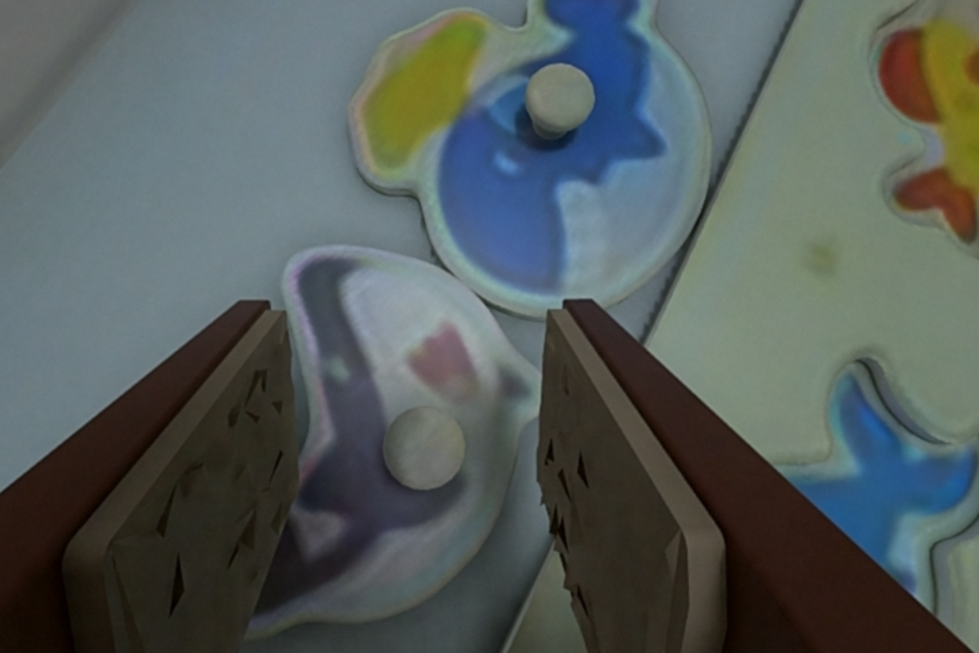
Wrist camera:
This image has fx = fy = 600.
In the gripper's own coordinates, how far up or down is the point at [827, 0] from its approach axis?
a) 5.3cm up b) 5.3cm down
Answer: a
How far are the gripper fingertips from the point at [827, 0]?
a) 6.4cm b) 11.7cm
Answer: b
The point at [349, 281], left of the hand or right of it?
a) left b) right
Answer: a
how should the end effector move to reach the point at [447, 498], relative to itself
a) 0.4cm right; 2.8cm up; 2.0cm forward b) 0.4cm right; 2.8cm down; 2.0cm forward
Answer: b
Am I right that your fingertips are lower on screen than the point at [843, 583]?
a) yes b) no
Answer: b
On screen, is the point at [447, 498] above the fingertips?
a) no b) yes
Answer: a
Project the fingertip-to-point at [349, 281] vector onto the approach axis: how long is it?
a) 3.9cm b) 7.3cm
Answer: a
